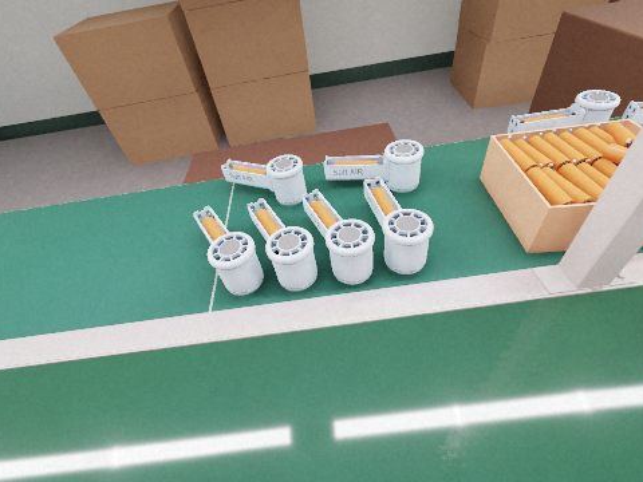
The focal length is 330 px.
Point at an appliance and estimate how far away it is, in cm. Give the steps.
Location: (245, 265)
Opposite edges: (207, 257), (253, 241)
Size in the image = √((253 - 207)² + (257 - 241)²) = 49 px
Physical size ≈ 5.4 cm
Depth = focal length · physical size / size in the image = 330 · 5.4 / 49 = 36.4 cm
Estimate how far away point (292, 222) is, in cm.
49.6
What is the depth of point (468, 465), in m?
0.262
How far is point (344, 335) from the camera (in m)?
0.356
